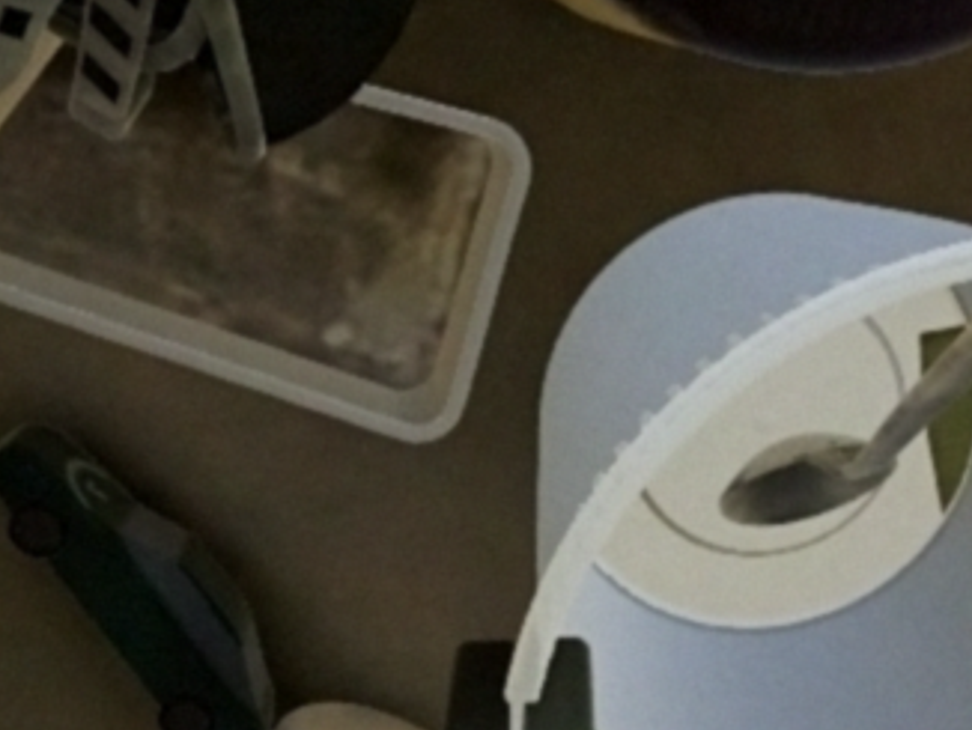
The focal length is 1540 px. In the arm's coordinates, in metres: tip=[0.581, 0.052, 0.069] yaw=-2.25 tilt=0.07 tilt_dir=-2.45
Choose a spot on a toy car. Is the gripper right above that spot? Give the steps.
Toy car: at (55, 478)
Going straight down, the gripper lands at: (495, 419)
Offset right in the image ≈ -0.076 m
Offset up in the image ≈ -0.003 m
Image right, in the arm's axes = (cos(yaw), sin(yaw)) = (cos(-2.25), sin(-2.25)) = (-0.628, -0.778)
Image up, in the arm's axes = (-sin(yaw), cos(yaw)) = (0.778, -0.628)
Move = offset right × image right + offset up × image up = -0.076 × (-0.628, -0.778) + (-0.003) × (0.778, -0.628) = (0.045, 0.061) m
Goal = tip + move = (0.581, 0.052) + (0.045, 0.061) = (0.626, 0.113) m
Distance to move = √(0.045² + 0.061²) = 0.076 m
Lined up (within 0.02 m)? 0.076 ≥ 0.02, so no
